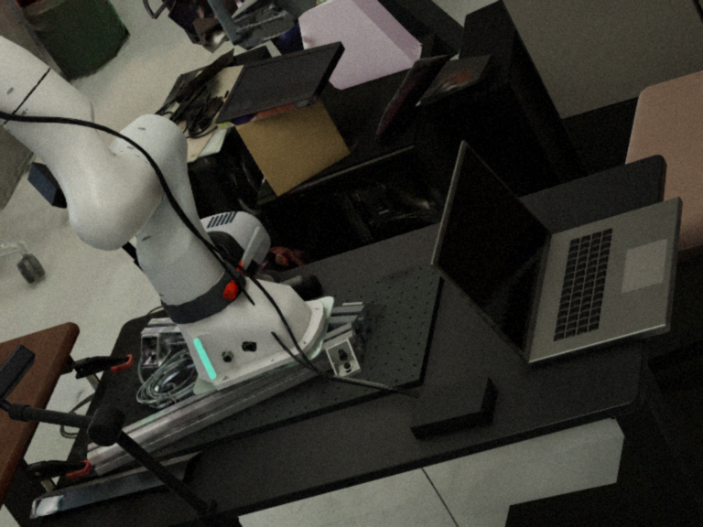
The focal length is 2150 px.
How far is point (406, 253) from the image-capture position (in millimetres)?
3443

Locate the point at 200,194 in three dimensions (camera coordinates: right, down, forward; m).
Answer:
(-0.323, -0.148, 4.587)

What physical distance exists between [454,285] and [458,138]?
5.484 ft

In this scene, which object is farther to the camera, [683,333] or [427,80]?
[427,80]

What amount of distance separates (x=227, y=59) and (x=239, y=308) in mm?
1740

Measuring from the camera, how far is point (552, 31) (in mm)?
4365

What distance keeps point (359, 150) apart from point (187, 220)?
127.8 centimetres

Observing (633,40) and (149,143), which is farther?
(633,40)

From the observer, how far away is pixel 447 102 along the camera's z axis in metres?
4.61

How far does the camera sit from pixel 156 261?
10.430ft

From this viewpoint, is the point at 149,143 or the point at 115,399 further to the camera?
the point at 115,399

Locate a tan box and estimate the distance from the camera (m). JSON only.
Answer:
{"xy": [305, 130], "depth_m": 4.360}

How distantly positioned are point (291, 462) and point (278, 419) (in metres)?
0.10

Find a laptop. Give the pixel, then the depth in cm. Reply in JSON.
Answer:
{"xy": [524, 273], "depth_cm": 312.3}

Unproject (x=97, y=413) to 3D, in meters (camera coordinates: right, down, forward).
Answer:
(-0.355, 0.209, 2.999)

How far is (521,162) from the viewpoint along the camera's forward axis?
4.47m

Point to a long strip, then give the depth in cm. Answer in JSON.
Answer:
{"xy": [75, 499], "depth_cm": 329.6}

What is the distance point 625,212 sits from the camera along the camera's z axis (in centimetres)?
320.4

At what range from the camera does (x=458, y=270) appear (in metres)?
2.98

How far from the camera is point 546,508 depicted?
3.95 meters
